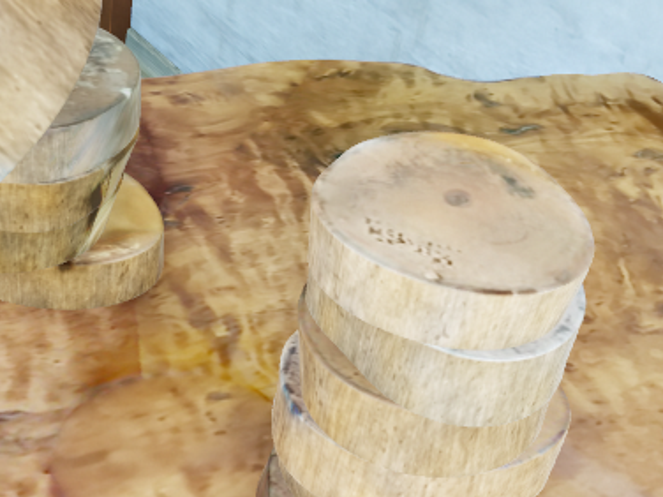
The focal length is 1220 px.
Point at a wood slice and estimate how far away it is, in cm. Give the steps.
Pixel: (441, 229)
Edges: (310, 216), (590, 263)
Apparent span = sqrt((590 - 310)**2 + (263 - 216)**2) = 284 px
Physical span ~ 6.8 cm
Distance from the camera = focal length * physical span / apparent span = 1220 * 6.8 / 284 = 29.2 cm
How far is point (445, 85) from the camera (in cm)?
60.7
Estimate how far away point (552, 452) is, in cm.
33.0
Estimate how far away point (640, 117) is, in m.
0.63
